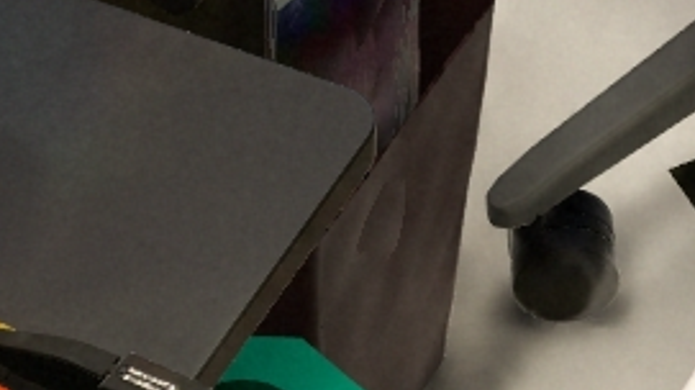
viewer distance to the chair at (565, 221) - 220 cm
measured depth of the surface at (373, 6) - 194 cm
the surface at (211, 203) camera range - 133 cm
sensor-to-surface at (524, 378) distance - 220 cm
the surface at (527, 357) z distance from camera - 221 cm
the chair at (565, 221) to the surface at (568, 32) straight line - 22 cm
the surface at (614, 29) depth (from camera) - 239 cm
